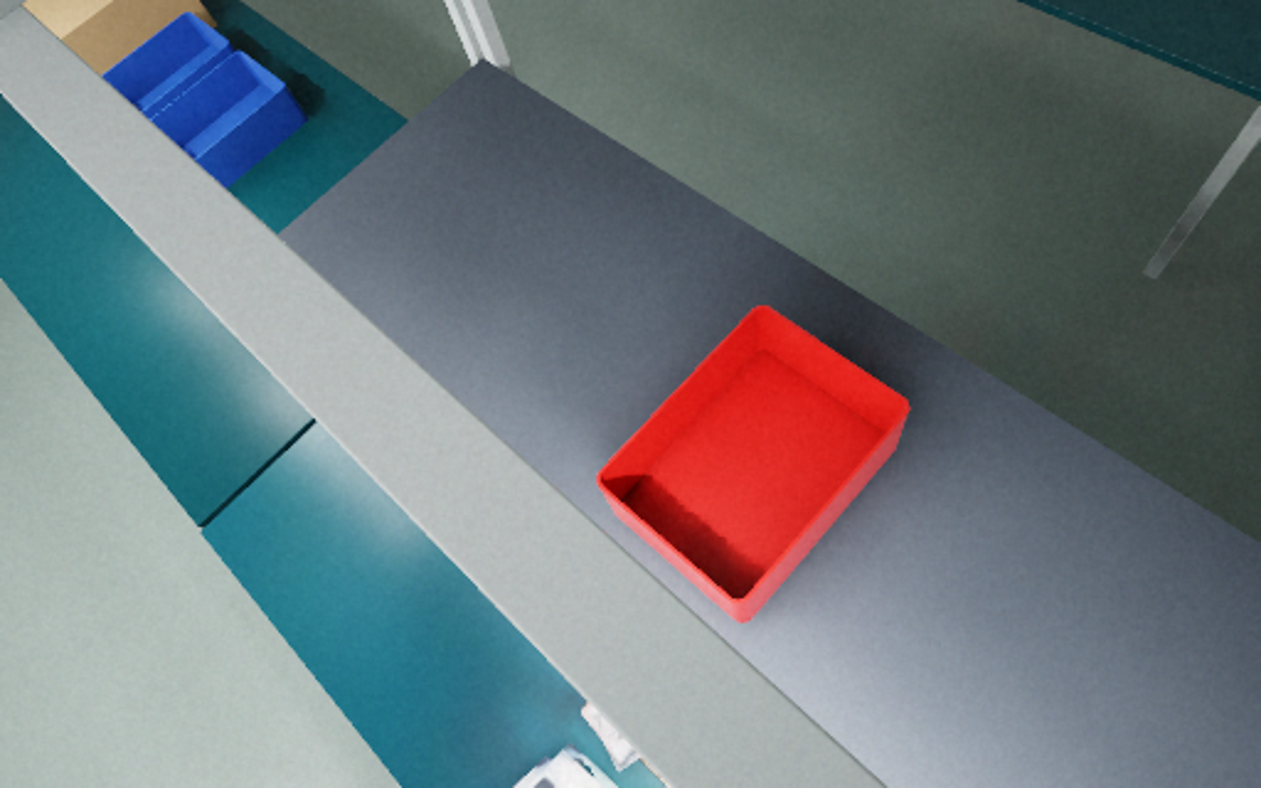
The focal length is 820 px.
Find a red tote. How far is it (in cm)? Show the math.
Position in the image: (762, 503)
Edge pixels: (665, 557), (842, 354)
Size in the image = sqrt((842 - 665)^2 + (557 - 354)^2) = 269 px
True size: about 31.6 cm
Depth = focal length * true size / size in the image = 820 * 31.6 / 269 = 96.3 cm
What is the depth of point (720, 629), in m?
0.946
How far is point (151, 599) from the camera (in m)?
2.383
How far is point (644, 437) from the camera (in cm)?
96.5
